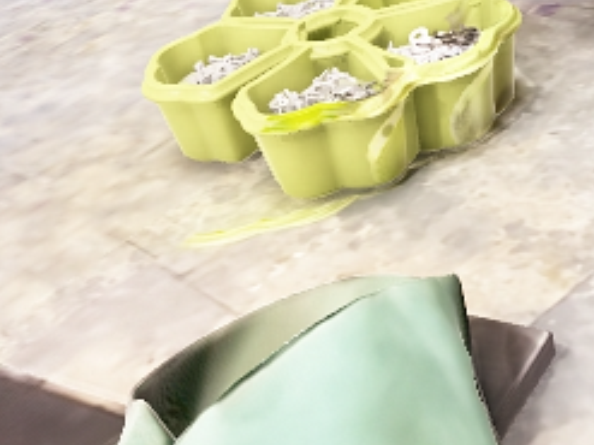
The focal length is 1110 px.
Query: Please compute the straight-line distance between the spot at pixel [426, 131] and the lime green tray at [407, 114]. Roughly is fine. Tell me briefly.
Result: Just about 2 cm.
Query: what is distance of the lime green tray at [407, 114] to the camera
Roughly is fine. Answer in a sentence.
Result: I'd estimate 58 cm.
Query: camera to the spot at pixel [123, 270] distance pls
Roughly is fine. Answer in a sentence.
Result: I'd say 59 cm.
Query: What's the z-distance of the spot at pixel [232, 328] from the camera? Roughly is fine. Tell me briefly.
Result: About 46 cm from the camera.
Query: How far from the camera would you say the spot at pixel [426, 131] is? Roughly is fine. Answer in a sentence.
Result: It's roughly 60 cm from the lens.
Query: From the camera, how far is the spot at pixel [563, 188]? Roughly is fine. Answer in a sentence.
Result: The camera is 55 cm from the spot at pixel [563, 188].
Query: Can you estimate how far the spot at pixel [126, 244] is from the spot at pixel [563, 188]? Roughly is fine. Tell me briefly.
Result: approx 24 cm
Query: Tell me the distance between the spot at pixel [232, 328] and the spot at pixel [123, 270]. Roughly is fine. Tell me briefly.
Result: roughly 15 cm
